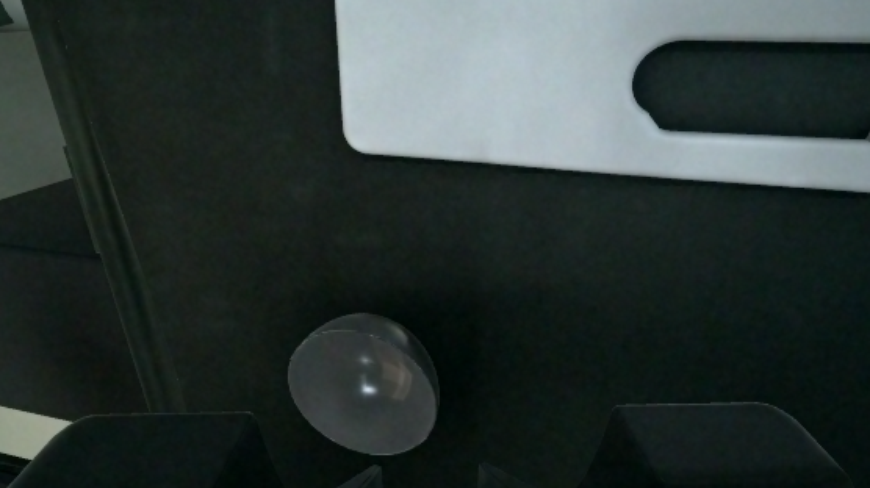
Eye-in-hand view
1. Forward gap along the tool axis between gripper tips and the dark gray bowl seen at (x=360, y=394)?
0.064 metres
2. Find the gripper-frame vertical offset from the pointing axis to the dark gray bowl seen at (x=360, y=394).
down by 0.024 metres
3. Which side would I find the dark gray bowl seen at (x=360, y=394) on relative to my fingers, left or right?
left
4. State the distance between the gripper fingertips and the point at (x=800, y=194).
0.150 metres
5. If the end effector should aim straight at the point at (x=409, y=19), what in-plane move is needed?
left by 0.004 metres, up by 0.132 metres
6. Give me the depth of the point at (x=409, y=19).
0.152 metres
